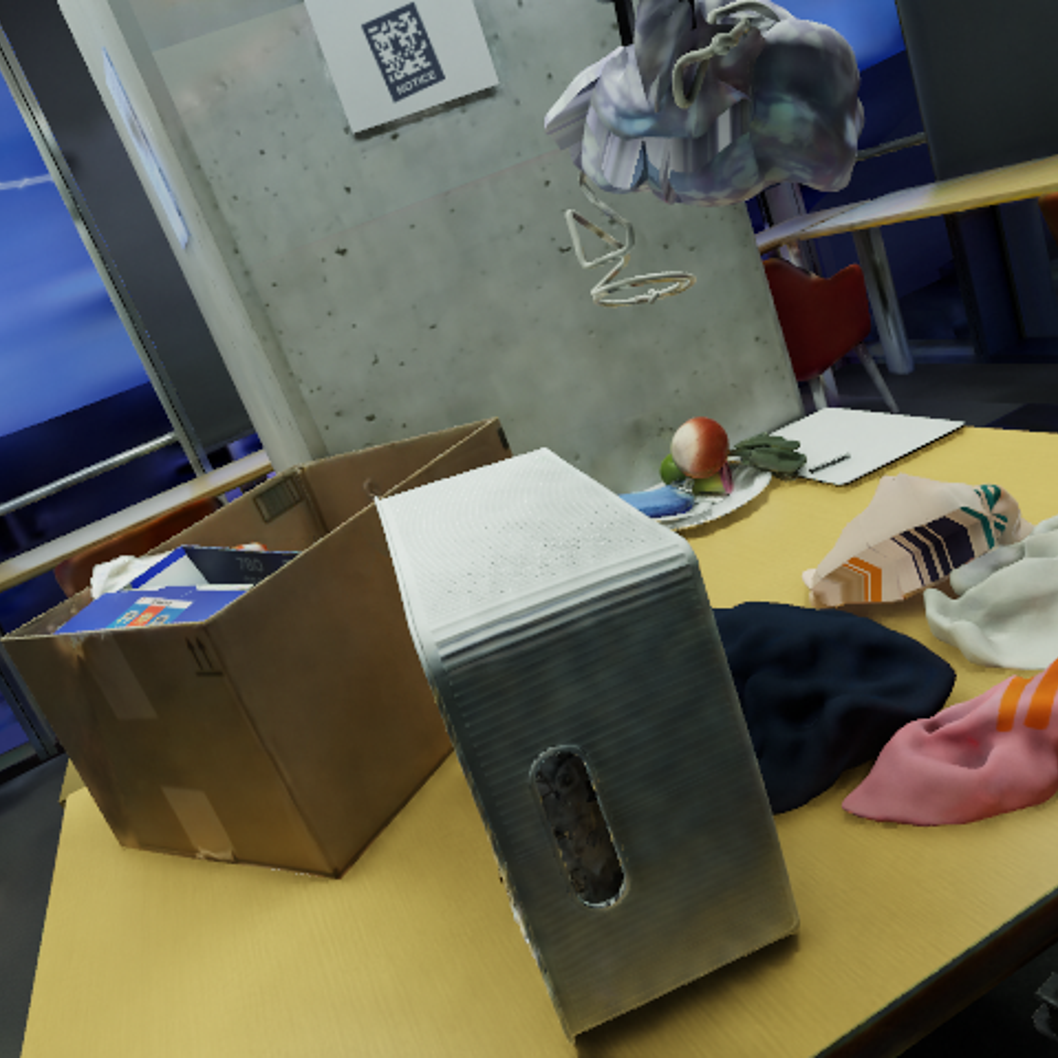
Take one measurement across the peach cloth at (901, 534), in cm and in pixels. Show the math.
True size ≈ 18.7 cm
Opposite edges: (806, 585), (996, 485)
Size in pixels = √((996 − 806)² + (585 − 485)²) = 215 px
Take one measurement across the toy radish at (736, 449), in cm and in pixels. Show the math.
True size ≈ 18.4 cm
Opposite edges: (670, 446), (799, 452)
Size in pixels = √((799 − 670)² + (452 − 446)²) = 129 px
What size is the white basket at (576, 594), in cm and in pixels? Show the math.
True size ≈ 40.3 cm
Opposite edges: (505, 461), (693, 980)
Size in pixels = √((693 − 505)² + (980 − 461)²) = 552 px
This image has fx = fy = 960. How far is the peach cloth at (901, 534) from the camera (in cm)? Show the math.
Depth = focal length × true size ÷ size in pixels = 960 × 18.7 ÷ 215 = 83.5 cm
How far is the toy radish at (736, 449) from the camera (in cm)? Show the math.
Depth = focal length × true size ÷ size in pixels = 960 × 18.4 ÷ 129 = 136.9 cm
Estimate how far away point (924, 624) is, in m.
0.874
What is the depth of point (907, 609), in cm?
91.0
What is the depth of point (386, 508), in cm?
80.5
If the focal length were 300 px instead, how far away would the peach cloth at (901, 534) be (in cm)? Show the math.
Depth = focal length × true size ÷ size in pixels = 300 × 18.7 ÷ 215 = 26.1 cm
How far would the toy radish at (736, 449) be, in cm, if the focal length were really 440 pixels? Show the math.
Depth = focal length × true size ÷ size in pixels = 440 × 18.4 ÷ 129 = 62.8 cm
